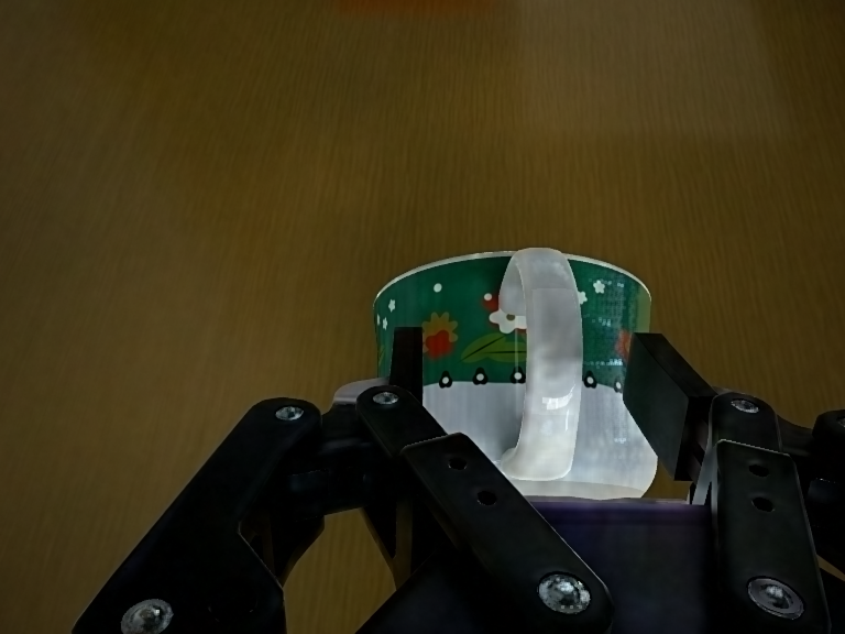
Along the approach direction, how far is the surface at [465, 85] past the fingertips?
11.5 inches from the fingertips.
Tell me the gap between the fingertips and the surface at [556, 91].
Distance is 11.8 inches.
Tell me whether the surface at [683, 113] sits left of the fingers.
no
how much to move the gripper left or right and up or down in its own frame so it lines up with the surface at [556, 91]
It's 2.6 inches to the right and 2.4 inches up.
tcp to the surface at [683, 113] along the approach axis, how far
It's 10.7 inches.
